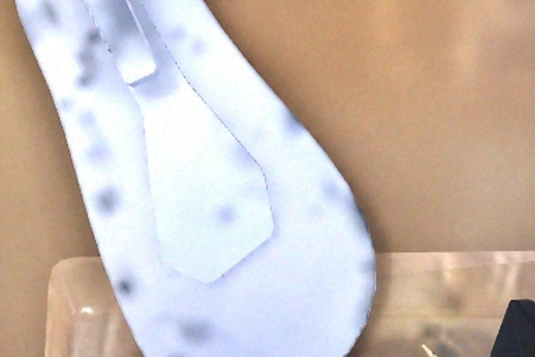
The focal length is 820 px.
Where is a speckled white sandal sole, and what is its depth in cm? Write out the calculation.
Position in the image: (181, 254)
Opposite edges: (90, 224), (320, 146)
Size in the image = √((320 - 90)² + (224 - 146)²) = 243 px
True size ≈ 4.4 cm
Depth = focal length × true size / size in the image = 820 × 4.4 / 243 = 14.8 cm
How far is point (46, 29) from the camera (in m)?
0.143
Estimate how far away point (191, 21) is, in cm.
14.3
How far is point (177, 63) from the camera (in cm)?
14.4
